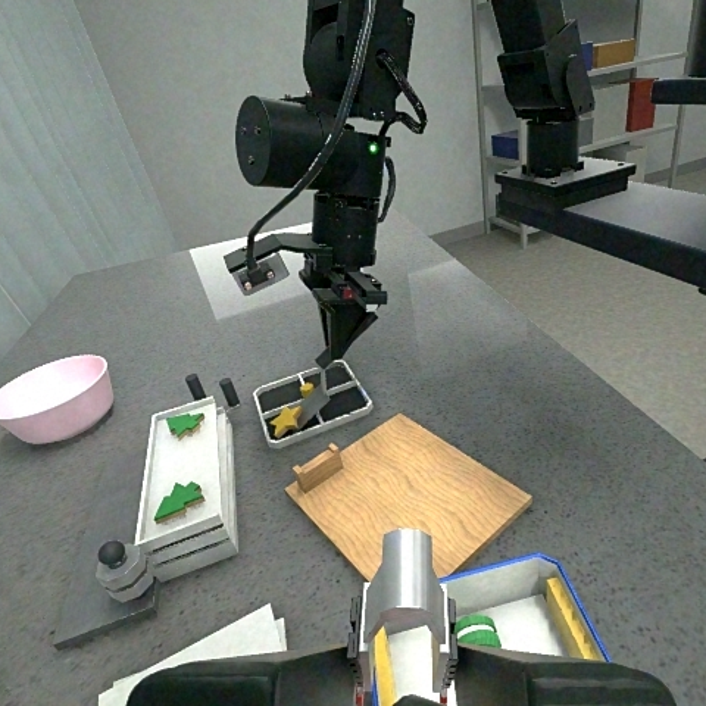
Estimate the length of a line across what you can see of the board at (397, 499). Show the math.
Actual size ≈ 13.1 cm
Endpoints: (339, 553), (454, 448)
Size in pixels = sqrt((454 - 339)^2 + (553 - 448)^2) = 156 px
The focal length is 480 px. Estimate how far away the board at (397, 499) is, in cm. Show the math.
Distance from the camera = focal length * actual size / size in pixels = 480 * 13.1 / 156 = 40.3 cm
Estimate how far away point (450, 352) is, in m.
0.578
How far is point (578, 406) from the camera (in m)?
0.463
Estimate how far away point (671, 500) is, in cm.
35.9
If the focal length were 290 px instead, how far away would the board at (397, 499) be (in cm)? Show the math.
Distance from the camera = focal length * actual size / size in pixels = 290 * 13.1 / 156 = 24.4 cm
